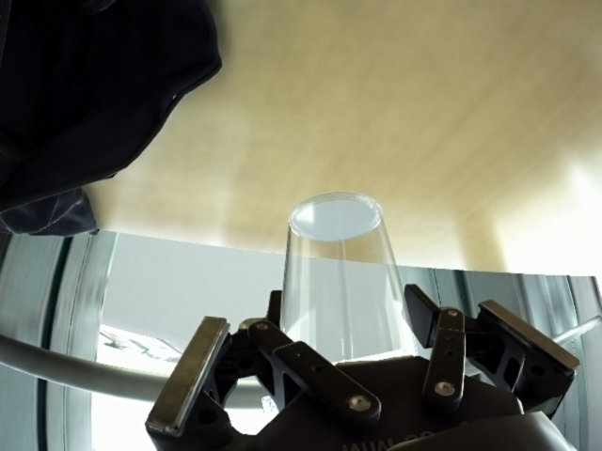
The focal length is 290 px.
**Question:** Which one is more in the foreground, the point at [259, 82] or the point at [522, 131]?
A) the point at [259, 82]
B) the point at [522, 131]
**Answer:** A

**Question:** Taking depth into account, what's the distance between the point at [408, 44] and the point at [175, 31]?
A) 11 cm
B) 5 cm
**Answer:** A

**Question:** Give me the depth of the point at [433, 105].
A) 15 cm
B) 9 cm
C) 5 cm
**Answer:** A

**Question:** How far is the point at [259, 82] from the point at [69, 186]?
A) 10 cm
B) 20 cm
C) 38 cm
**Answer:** A

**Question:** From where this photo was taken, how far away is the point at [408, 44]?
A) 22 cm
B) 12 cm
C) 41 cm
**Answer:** B

